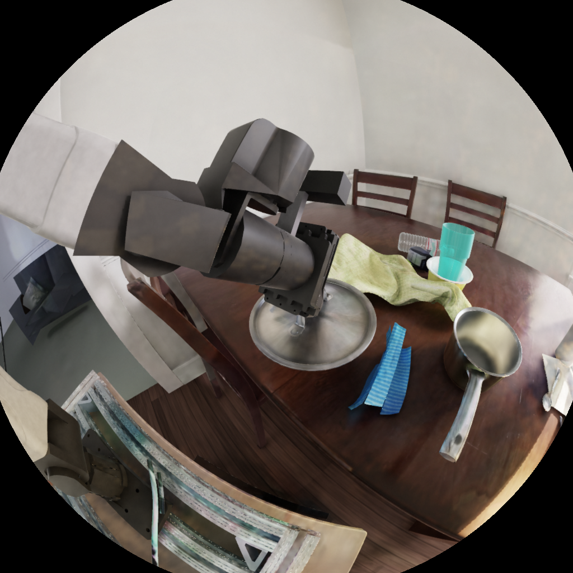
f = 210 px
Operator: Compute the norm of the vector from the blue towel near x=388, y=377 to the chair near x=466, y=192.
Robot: 139.0 cm
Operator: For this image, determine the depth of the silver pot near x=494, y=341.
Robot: 26.1 cm
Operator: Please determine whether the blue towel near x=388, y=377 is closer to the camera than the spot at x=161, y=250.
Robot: No
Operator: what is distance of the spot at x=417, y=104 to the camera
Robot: 85.5 cm
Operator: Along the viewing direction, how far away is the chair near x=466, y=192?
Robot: 90.4 cm
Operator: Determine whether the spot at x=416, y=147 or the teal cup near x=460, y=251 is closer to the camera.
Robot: The teal cup near x=460, y=251
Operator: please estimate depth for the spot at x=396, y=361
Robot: 26.9 cm
